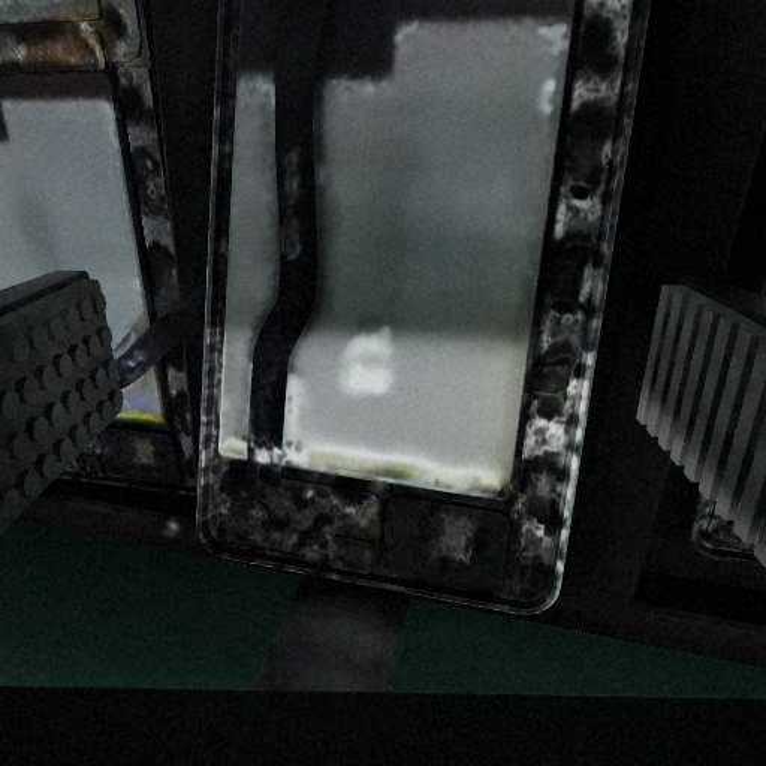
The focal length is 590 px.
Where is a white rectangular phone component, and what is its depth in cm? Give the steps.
Position in the image: (492, 314)
Endpoints: (206, 291), (604, 308)
Size in pixels = √((604 − 206)² + (308 − 291)²) = 398 px
Actual size ≈ 7.7 cm
Distance from the camera = focal length × actual size / size in pixels = 590 × 7.7 / 398 = 11.4 cm
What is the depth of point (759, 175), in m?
0.12
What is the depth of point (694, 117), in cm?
10.4
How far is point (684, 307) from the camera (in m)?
0.08
